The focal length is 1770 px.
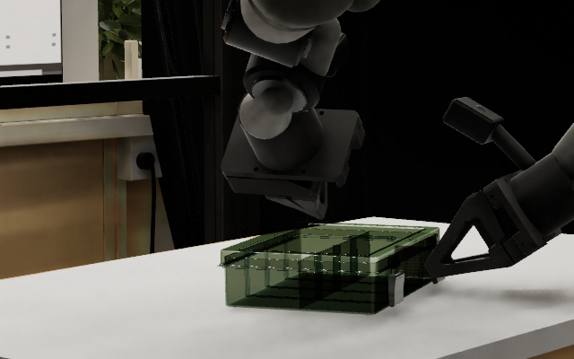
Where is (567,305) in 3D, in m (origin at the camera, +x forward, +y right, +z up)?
(1.440, 0.228, -0.102)

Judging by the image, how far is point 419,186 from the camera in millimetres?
2972

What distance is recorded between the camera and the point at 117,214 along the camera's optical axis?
3336mm

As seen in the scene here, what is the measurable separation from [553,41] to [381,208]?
0.44 m

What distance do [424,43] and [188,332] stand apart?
5.495ft

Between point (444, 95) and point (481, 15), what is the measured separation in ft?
0.51

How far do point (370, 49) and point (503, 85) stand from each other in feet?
0.87

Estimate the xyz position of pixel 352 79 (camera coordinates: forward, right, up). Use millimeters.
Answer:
(3048, 113, 172)

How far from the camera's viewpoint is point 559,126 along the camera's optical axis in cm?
278.0

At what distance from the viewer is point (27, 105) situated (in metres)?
2.60

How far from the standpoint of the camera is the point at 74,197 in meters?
3.25

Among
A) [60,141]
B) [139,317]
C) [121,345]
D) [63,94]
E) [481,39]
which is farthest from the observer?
[60,141]

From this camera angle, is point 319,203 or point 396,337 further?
point 319,203

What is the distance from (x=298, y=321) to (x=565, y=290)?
270mm

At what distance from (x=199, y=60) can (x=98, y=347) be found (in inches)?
77.29

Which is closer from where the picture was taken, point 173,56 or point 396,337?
point 396,337

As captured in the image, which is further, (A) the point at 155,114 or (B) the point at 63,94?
(A) the point at 155,114

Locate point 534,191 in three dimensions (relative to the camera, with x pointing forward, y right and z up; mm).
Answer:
(1459, 204, -10)

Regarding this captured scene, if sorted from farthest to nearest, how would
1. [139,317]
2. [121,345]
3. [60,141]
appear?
[60,141] → [139,317] → [121,345]

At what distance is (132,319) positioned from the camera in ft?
4.54

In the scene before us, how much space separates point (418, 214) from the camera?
2.98m

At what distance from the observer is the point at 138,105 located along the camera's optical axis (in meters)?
3.36

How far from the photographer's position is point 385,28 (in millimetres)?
2956
